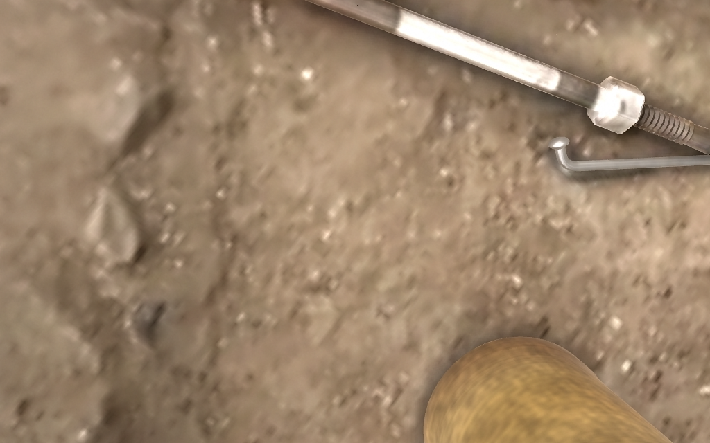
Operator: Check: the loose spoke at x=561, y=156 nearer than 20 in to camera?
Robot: Yes
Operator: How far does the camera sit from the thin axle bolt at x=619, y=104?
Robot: Approximately 23.4 cm
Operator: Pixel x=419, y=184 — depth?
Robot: Approximately 23.8 cm
